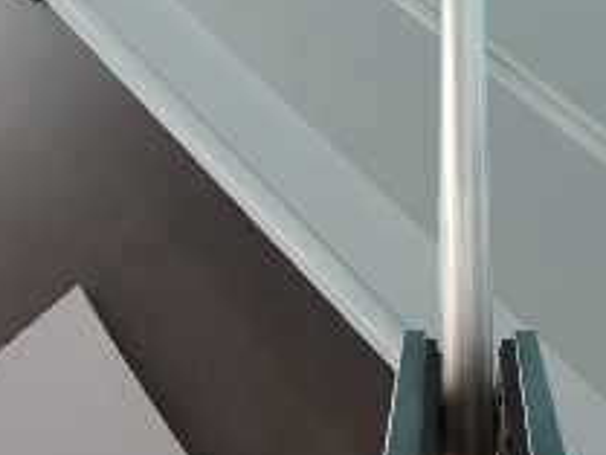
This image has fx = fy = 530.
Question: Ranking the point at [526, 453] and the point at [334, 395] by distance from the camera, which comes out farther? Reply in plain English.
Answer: The farther one is the point at [334, 395].

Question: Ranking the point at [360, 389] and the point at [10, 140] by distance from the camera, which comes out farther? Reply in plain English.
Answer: The farther one is the point at [10, 140].

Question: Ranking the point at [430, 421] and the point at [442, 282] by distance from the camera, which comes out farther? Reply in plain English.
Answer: The farther one is the point at [442, 282].

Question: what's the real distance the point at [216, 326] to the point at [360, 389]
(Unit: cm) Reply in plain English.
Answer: I get 8.7cm.

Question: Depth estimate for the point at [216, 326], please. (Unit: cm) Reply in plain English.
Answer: Depth: 29.8cm.

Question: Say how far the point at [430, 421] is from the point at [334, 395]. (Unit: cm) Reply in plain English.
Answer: They're about 19.1cm apart.

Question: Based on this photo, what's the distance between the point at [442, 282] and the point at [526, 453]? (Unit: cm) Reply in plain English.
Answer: Around 4.4cm, point to point.

